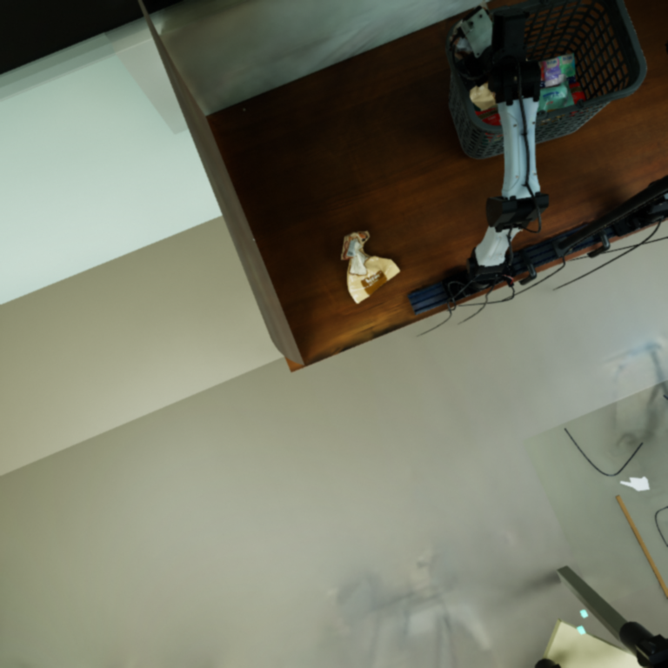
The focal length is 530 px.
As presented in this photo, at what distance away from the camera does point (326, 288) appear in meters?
1.52

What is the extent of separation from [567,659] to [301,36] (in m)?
1.80

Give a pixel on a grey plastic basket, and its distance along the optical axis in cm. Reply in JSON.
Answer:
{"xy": [617, 20], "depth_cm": 128.6}

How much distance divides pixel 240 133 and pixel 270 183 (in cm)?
18.0

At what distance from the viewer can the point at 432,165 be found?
5.060 ft

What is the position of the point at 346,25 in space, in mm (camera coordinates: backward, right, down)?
(-1446, 35, -844)

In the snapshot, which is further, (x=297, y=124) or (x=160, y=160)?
(x=160, y=160)

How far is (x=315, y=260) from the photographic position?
5.019ft

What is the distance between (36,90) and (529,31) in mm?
1239

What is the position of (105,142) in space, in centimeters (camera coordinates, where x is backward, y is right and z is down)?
(-153.1, -66.2, -55.6)

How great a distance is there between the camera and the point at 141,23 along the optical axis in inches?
47.75

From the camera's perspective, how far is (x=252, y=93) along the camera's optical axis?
1.57 m

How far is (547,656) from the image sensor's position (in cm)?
139.9

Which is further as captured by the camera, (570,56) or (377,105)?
(377,105)

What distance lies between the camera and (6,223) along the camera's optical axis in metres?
1.74

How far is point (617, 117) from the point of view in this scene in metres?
1.53

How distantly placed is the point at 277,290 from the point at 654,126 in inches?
46.61

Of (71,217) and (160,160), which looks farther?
(71,217)
